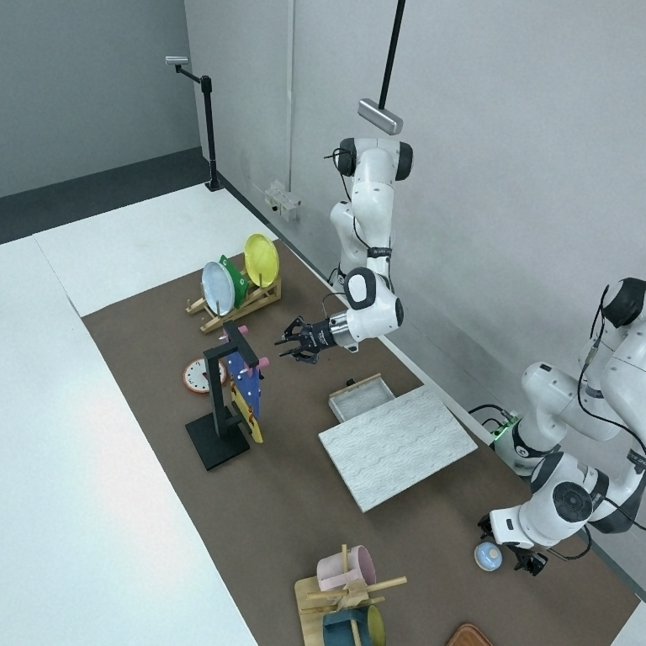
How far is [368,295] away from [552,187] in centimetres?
79.9

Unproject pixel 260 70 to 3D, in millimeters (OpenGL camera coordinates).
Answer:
(-342, 1381, -2463)

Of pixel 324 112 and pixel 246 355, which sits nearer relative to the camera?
pixel 246 355

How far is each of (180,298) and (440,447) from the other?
1.005 meters

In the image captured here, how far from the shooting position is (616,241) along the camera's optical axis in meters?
1.353

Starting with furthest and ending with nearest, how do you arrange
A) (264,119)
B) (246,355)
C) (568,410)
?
(264,119) > (568,410) > (246,355)

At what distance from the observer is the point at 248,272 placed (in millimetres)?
1596

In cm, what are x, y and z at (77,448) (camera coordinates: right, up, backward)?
(-66.4, -34.1, -122.2)

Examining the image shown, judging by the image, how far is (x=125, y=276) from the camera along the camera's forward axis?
1.651 meters

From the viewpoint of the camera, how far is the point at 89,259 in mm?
1689

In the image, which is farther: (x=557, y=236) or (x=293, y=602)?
(x=557, y=236)

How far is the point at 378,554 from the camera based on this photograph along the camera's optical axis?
111.5cm

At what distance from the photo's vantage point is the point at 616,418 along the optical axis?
1105 mm

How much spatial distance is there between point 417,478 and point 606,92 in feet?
3.757

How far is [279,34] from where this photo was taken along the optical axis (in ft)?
7.241

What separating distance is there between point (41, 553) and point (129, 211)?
132.0 centimetres

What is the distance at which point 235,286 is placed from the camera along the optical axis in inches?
59.35

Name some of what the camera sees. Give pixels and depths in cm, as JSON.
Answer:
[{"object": "light blue plate", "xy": [216, 272], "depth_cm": 150.1}, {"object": "white rectangular box", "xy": [377, 458], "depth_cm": 119.2}, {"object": "sign post", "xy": [215, 426], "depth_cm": 123.9}, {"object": "wooden plate rack", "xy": [209, 326], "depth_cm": 150.1}, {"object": "yellow plate", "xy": [262, 256], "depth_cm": 154.2}, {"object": "light blue dome", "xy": [484, 553], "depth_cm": 111.0}]
